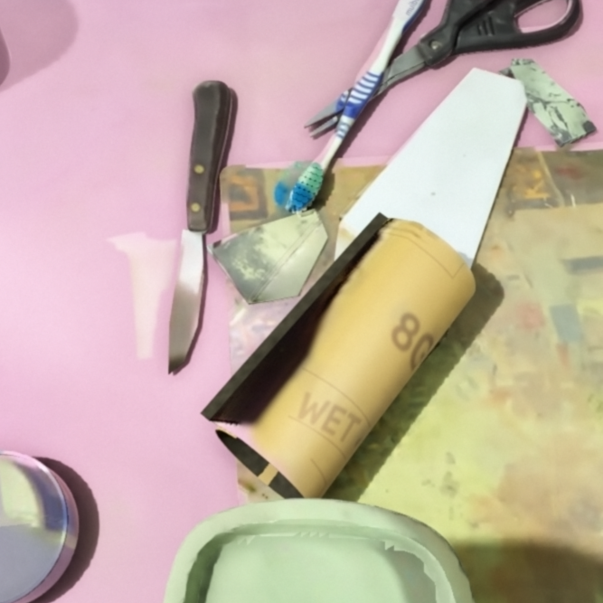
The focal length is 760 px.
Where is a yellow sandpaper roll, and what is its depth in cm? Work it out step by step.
Location: (347, 336)
Opposite edges: (248, 469), (446, 241)
Apparent span = √((446 − 248)² + (469 − 241)²) = 302 px
True span ≈ 14.4 cm
Depth = focal length × true span ÷ apparent span = 760 × 14.4 ÷ 302 = 36.2 cm
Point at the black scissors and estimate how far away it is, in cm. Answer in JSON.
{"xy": [486, 26], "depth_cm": 45.9}
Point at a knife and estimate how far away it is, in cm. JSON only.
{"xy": [208, 92], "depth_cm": 44.7}
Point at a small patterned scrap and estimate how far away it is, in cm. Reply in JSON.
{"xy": [542, 87], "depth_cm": 44.9}
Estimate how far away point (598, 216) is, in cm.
41.7
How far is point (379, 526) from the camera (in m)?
0.20
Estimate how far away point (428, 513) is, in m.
0.36
